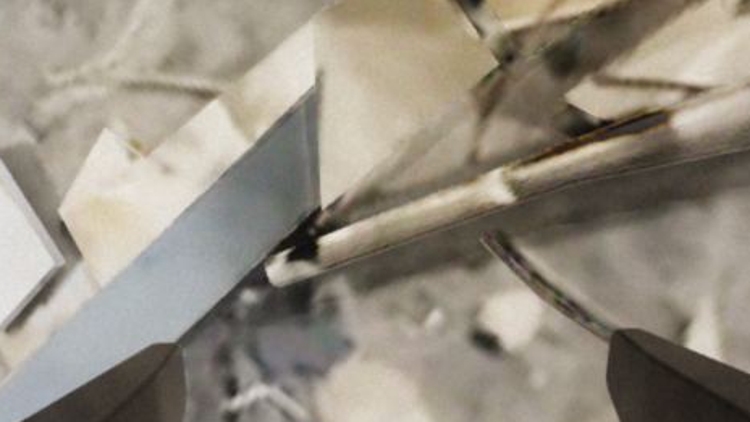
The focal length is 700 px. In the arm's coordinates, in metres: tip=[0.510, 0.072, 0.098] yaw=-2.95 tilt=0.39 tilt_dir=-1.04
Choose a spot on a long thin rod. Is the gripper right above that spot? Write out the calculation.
Long thin rod: at (744, 115)
Where the gripper would land: (413, 325)
Error right in the picture ≈ 0.074 m
Error up in the picture ≈ 0.046 m
Picture right, in the arm's axes = (cos(yaw), sin(yaw)) = (cos(-2.95), sin(-2.95)) = (-0.982, -0.190)
Picture up, in the arm's axes = (-sin(yaw), cos(yaw)) = (0.190, -0.982)
Move = error right × picture right + error up × picture up = 0.074 × (-0.982, -0.190) + 0.046 × (0.190, -0.982) = (-0.064, -0.059) m
Goal = tip + move = (0.510, 0.072) + (-0.064, -0.059) = (0.446, 0.013) m
Length of the move = √((-0.064)² + (-0.059)²) = 0.087 m
Lined up (within 0.02 m)? 0.087 ≥ 0.02, so no
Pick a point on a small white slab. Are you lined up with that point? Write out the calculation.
Small white slab: at (15, 248)
Where the gripper would land: (413, 325)
Error right in the picture ≈ -0.095 m
Error up in the picture ≈ 0.021 m
Picture right, in the arm's axes = (cos(yaw), sin(yaw)) = (cos(-2.95), sin(-2.95)) = (-0.982, -0.190)
Picture up, in the arm's axes = (-sin(yaw), cos(yaw)) = (0.190, -0.982)
Move = error right × picture right + error up × picture up = -0.095 × (-0.982, -0.190) + 0.021 × (0.190, -0.982) = (0.097, -0.003) m
Goal = tip + move = (0.510, 0.072) + (0.097, -0.003) = (0.607, 0.069) m
Length of the move = √(0.097² + (-0.003)²) = 0.097 m
Lined up (within 0.02 m)? 0.097 ≥ 0.02, so no
